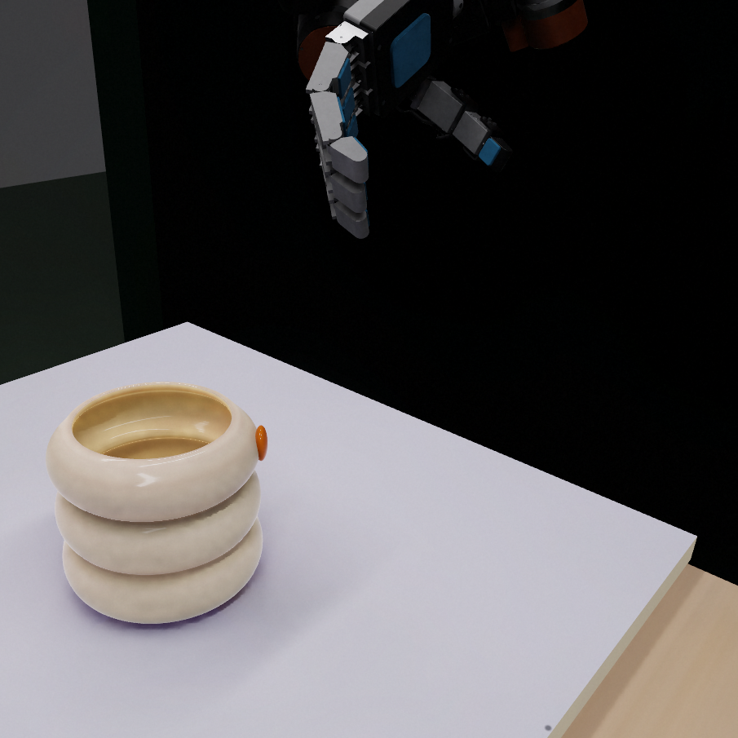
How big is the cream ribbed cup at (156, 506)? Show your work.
Physical span ≈ 13.1 cm
Edges: (156, 381), (156, 623)
Apparent span = 623 - 381 = 242 px
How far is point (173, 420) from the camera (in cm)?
47.3
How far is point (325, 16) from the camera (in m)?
0.913
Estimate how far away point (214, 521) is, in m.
0.409
